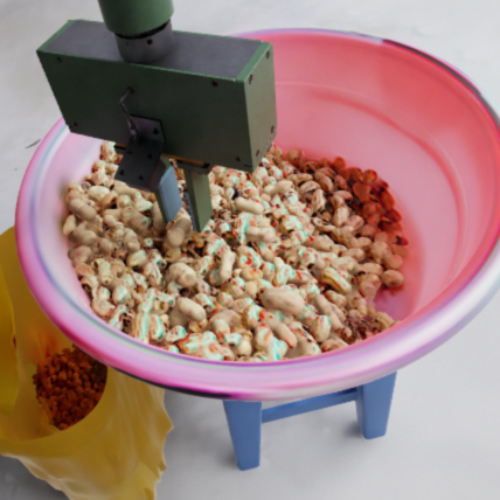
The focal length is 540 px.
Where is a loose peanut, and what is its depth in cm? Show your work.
Location: (294, 306)
Edge pixels: (261, 295), (303, 305)
Size in pixels = √((303 - 261)² + (305 - 295)²) = 43 px
Actual size ≈ 3.3 cm
Distance from the camera = focal length × actual size / size in pixels = 540 × 3.3 / 43 = 41.4 cm
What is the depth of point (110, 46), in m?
0.354
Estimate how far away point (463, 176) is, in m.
0.455
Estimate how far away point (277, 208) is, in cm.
53.2
